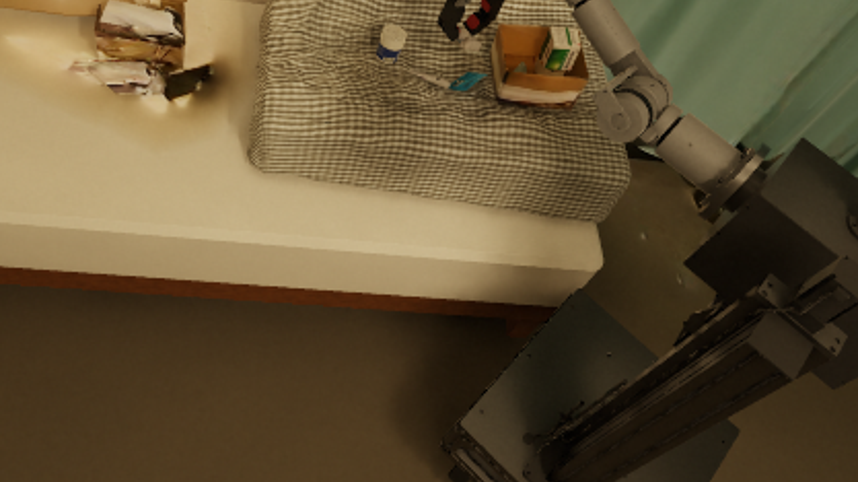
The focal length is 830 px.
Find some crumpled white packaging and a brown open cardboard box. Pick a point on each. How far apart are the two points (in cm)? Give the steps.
Crumpled white packaging: at (136, 77), depth ≈ 211.1 cm
Brown open cardboard box: at (523, 38), depth ≈ 218.5 cm
Offset across the image ≈ 100.6 cm
Depth offset = 218.5 - 211.1 = 7.4 cm
Straight-line distance = √(offset across the image² + depth offset²) = √(100.6² + 7.4²) = 100.9 cm
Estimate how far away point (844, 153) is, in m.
2.956
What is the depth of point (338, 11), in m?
2.165
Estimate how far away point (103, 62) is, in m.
2.123
